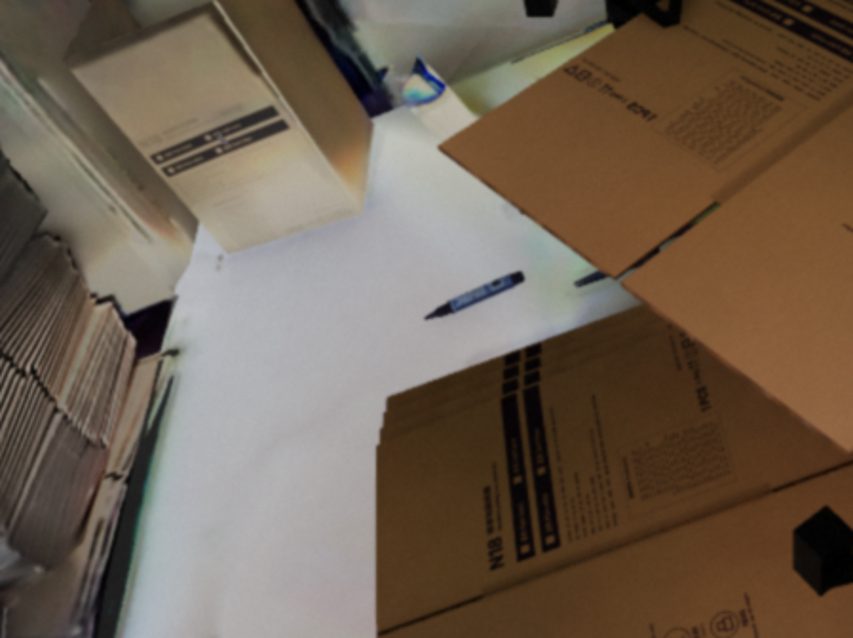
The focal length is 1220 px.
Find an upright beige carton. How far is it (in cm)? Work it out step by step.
Location: (246, 112)
Edges: (142, 154), (320, 40)
Apparent size = √((320 − 142)² + (154 − 40)²) = 211 px
True size ≈ 26.5 cm
Distance from the camera = focal length × true size / apparent size = 1220 × 26.5 / 211 = 153.2 cm
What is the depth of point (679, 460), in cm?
99.6
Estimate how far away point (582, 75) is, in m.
0.965
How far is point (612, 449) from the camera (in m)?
1.032
